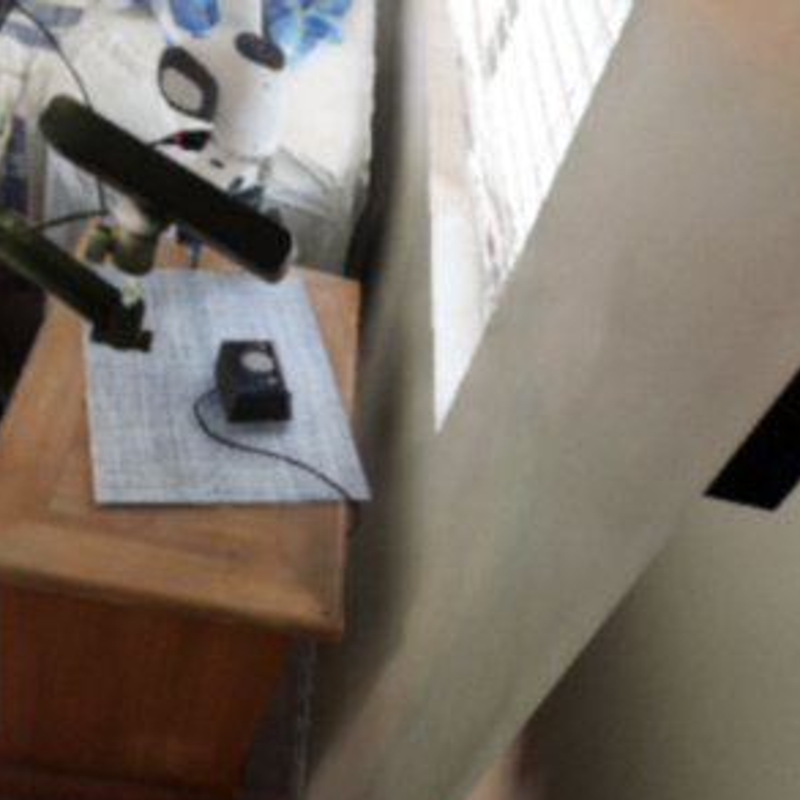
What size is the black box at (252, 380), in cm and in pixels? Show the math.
True size ≈ 10.6 cm
Edge pixels: (252, 341), (252, 423)
Size in pixels = 423 - 341 = 82 px
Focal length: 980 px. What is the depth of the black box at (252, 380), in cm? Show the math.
Depth = focal length × true size / size in pixels = 980 × 10.6 / 82 = 126.7 cm
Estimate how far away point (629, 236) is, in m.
0.697
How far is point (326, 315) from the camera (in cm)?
144.4
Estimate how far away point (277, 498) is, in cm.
117.1
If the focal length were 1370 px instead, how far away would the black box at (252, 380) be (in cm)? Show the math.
Depth = focal length × true size / size in pixels = 1370 × 10.6 / 82 = 177.1 cm
